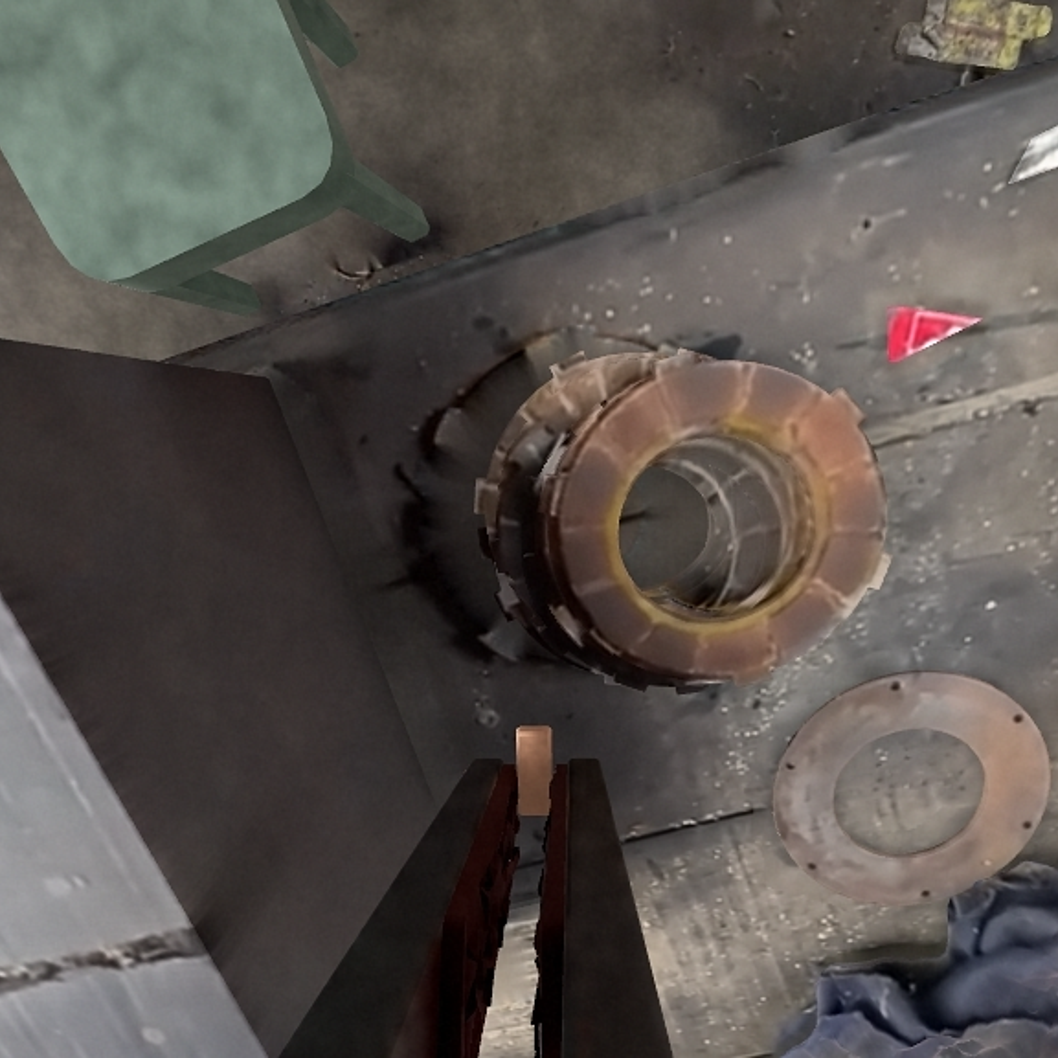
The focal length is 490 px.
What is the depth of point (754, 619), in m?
0.15
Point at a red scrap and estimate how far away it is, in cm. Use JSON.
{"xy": [902, 322], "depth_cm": 15.1}
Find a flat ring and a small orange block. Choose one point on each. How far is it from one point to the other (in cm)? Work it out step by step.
Flat ring: at (897, 697), depth ~ 18.2 cm
Small orange block: at (535, 772), depth ~ 8.0 cm
Difference in the image plane ~ 12.9 cm
Depth difference = 18.2 - 8.0 = 10.2 cm
Straight-line distance = sqrt(difference in the image plane**2 + depth difference**2) = sqrt(12.9**2 + 10.2**2) = 16.4 cm
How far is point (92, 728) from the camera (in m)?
0.09
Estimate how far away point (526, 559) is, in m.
0.15
